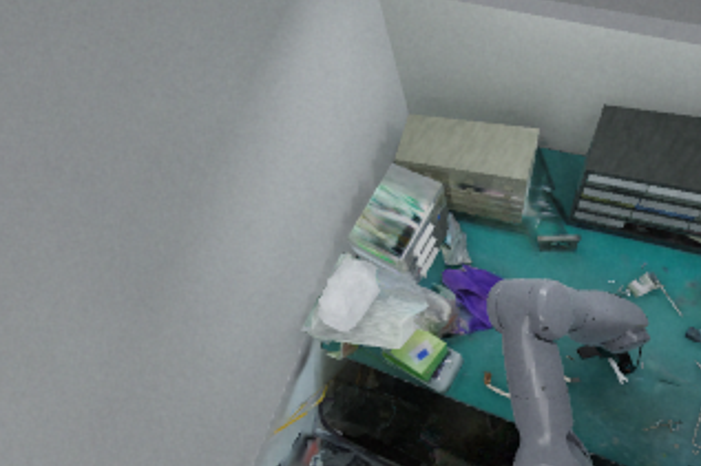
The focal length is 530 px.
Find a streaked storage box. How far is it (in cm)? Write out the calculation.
Position in the image: (390, 226)
Edge pixels: (382, 268), (423, 176)
Size in the image = sqrt((423 - 382)^2 + (268 - 176)^2) = 101 px
True size ≈ 25.3 cm
Depth = focal length * true size / size in the image = 530 * 25.3 / 101 = 132.8 cm
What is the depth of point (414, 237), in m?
1.30
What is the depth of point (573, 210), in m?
1.39
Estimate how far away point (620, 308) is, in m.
1.00
